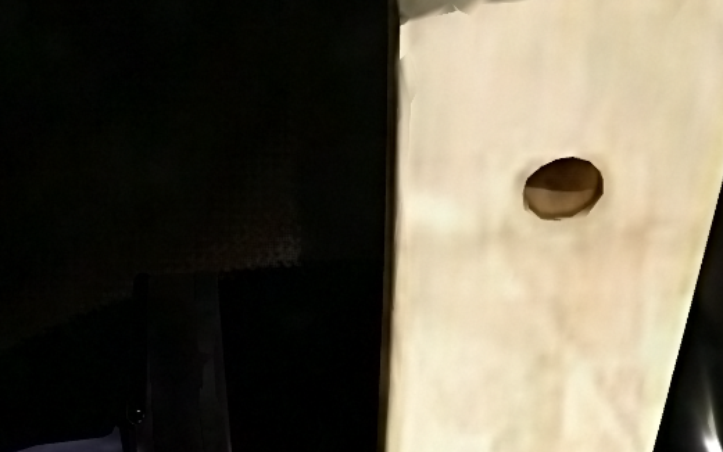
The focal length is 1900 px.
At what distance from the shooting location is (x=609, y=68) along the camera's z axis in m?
0.140

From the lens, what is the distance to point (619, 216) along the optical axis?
15.1cm

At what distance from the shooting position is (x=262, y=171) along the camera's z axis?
240 millimetres

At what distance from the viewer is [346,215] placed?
0.801 feet

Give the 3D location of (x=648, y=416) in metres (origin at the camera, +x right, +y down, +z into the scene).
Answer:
(0.025, 0.017, 0.169)

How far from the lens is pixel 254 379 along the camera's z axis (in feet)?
0.835

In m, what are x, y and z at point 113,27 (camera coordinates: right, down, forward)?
(-0.030, -0.024, 0.229)

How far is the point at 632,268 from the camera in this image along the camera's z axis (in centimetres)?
15.5

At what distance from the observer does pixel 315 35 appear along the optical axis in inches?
9.15

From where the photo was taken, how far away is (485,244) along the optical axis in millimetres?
152

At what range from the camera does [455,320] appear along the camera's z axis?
157 millimetres
